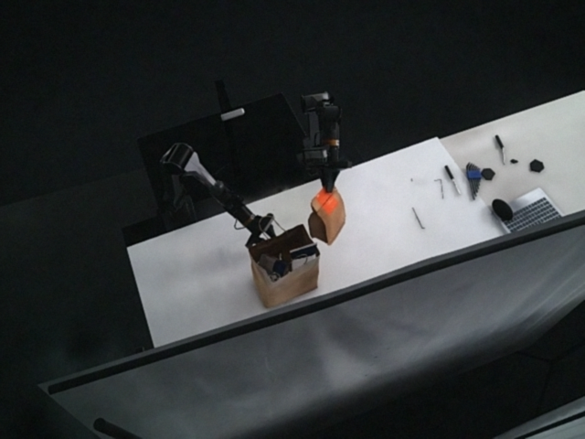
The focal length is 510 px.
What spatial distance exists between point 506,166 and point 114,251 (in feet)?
6.57

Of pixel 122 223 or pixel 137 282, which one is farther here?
pixel 122 223

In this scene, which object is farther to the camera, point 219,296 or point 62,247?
point 62,247

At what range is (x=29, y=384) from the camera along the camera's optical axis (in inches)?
95.01

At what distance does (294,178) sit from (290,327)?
3.956 feet

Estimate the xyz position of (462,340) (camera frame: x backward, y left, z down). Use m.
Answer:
(-1.658, -0.554, 0.394)

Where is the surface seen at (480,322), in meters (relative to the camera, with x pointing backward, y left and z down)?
(-1.511, -0.557, 0.305)

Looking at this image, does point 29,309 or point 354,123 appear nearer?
point 29,309

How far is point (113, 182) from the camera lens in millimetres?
2996

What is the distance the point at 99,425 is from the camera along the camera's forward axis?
842 mm

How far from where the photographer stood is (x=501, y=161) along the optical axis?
7.038 ft

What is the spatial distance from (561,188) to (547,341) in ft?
2.70

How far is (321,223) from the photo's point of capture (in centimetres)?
154.4

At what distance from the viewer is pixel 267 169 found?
2.23 meters

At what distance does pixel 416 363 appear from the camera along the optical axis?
170.1 cm

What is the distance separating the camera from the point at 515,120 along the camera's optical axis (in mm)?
2257

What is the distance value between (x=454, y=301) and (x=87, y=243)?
85.86 inches

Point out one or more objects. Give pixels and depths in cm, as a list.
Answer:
- brown paper bag (290, 286): 171.6 cm
- black mouse (498, 208): 198.2 cm
- brown paper pouch (330, 221): 154.4 cm
